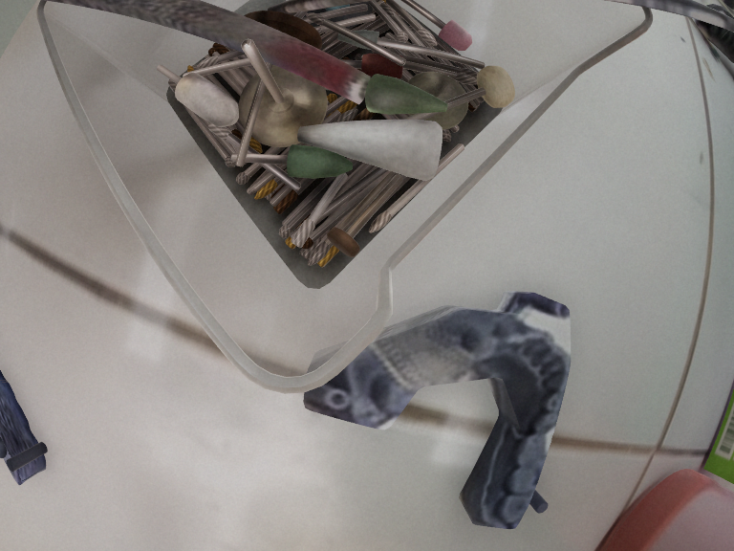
Checking: how far is the small green grinding point seen at [301, 162] from my camera right now in meters? Answer in JSON.
Answer:
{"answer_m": 0.074}
Checking: how far is the large green grinding point seen at [394, 93] from my camera right now in meters? Answer in JSON.
Answer:
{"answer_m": 0.072}
Checking: how far is the spot at [469, 319] from my camera right now in meters? Answer in JSON.
Answer:
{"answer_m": 0.079}
Checking: how far is the white polishing cone seen at [365, 144] from my camera right now in meters? Answer in JSON.
Answer:
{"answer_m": 0.071}
